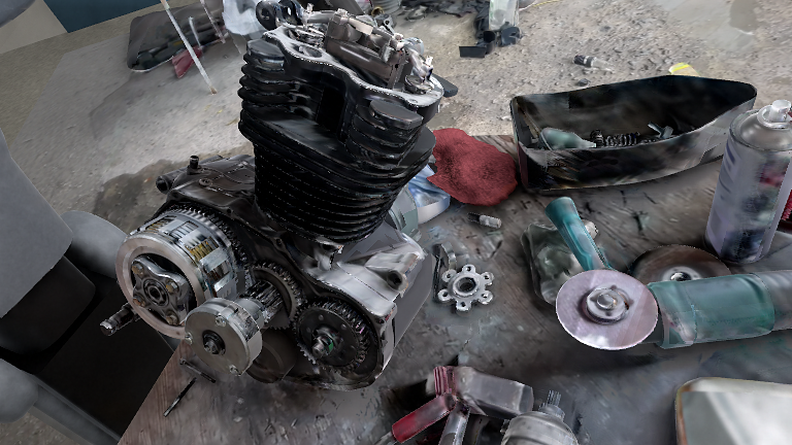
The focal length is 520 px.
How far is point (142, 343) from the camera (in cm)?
82.5
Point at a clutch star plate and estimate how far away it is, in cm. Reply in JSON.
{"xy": [462, 278], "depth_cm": 65.5}
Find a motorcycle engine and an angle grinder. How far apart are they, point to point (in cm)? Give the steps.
Motorcycle engine: pixel (236, 258), depth ≈ 50.4 cm
Angle grinder: pixel (635, 318), depth ≈ 47.5 cm
Gap across the image ≈ 38.0 cm
Depth gap = 50.4 − 47.5 = 2.9 cm
Total distance = √(gap across the image² + depth gap²) = √(38.0² + 2.9²) = 38.1 cm
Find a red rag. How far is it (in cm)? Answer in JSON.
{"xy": [458, 171], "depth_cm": 74.8}
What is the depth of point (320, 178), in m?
0.424
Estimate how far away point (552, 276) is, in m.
0.613
